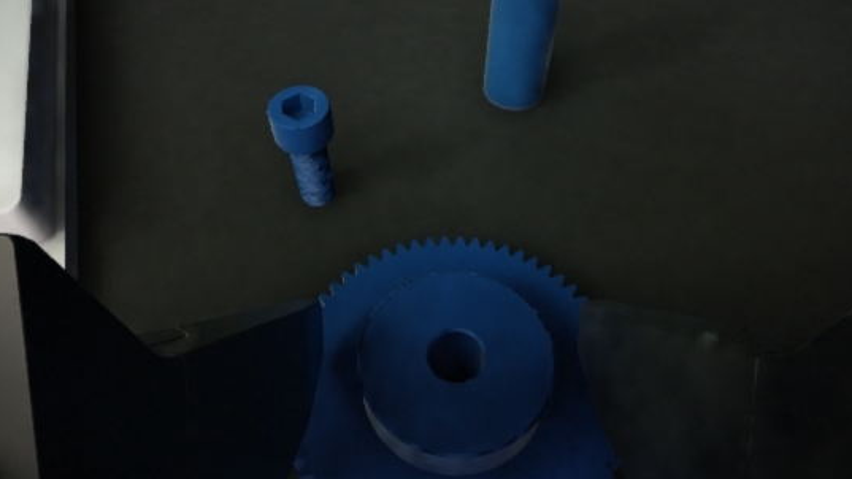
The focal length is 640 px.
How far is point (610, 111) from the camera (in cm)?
16.8
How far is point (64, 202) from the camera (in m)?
0.143
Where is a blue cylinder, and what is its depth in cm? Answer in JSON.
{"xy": [511, 70], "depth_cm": 15.7}
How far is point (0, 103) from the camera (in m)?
0.142
